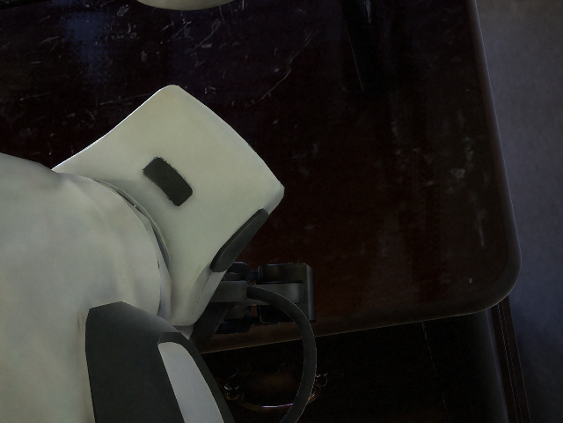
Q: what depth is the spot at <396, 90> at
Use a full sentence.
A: Relative to the camera, the spot at <396, 90> sits at a depth of 0.842 meters.
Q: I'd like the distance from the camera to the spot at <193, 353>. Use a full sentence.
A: The estimated depth of the spot at <193, 353> from the camera is 0.405 meters.
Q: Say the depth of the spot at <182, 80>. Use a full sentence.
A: The camera sees the spot at <182, 80> at a depth of 0.894 meters.
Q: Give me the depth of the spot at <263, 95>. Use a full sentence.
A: The estimated depth of the spot at <263, 95> from the camera is 0.867 meters.
